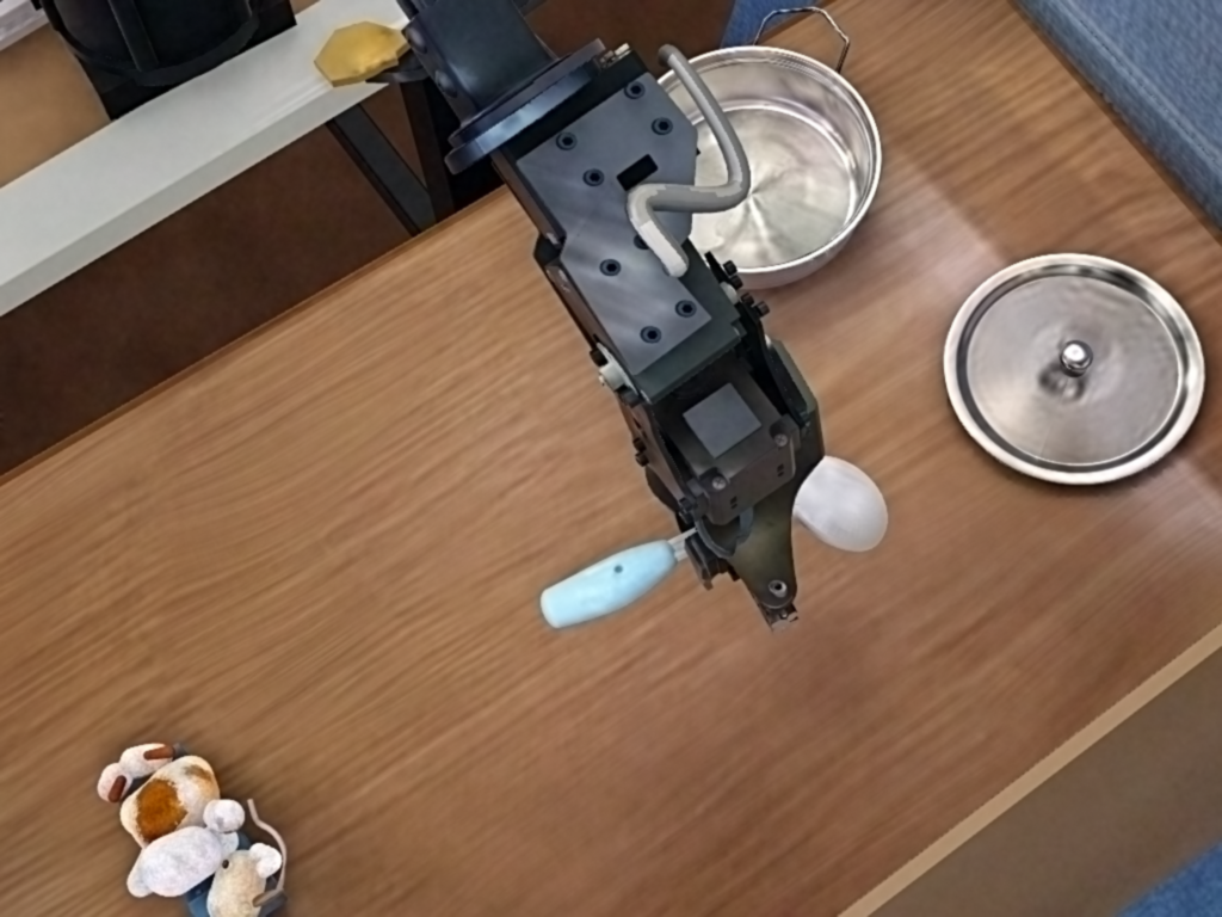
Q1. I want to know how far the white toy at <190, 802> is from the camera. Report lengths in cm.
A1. roughly 82.4 cm

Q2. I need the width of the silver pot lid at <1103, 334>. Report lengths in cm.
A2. roughly 9.9 cm

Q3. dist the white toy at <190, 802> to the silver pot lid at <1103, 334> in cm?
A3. roughly 38.4 cm

